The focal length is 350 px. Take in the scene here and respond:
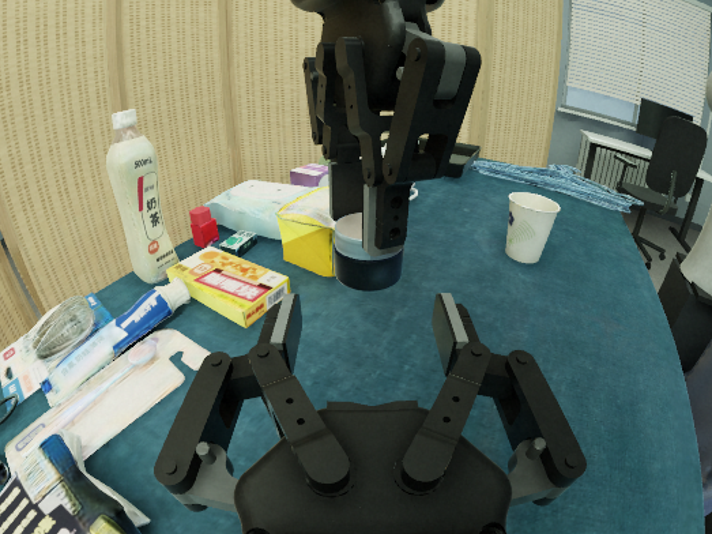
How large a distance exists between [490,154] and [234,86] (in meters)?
1.108

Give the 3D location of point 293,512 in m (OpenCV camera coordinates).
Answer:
(-0.017, 0.067, 0.077)

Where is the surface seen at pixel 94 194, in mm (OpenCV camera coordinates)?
(-794, -221, 829)

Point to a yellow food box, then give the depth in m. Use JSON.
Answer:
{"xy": [204, 269], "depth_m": 0.396}

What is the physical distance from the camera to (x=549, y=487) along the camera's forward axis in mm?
83

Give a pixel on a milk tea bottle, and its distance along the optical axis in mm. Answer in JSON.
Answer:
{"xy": [140, 172], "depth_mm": 340}

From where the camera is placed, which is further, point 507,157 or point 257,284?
point 507,157

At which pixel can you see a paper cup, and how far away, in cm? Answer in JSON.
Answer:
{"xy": [524, 228], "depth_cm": 42.4}

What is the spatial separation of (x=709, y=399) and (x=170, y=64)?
159.3 cm

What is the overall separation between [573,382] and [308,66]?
13.32 inches

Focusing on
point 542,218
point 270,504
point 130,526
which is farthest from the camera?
point 542,218

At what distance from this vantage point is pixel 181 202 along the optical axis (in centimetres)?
119.4

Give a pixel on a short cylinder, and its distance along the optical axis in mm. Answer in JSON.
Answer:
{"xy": [385, 271], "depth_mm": 192}

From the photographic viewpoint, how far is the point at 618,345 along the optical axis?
0.302 metres

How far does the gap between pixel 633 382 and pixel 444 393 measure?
30.0 centimetres

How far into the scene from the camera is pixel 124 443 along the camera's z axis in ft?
0.692

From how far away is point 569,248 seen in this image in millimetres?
492

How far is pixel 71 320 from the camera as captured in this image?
0.282 meters

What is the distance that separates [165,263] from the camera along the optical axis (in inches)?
15.94

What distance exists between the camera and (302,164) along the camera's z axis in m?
1.417
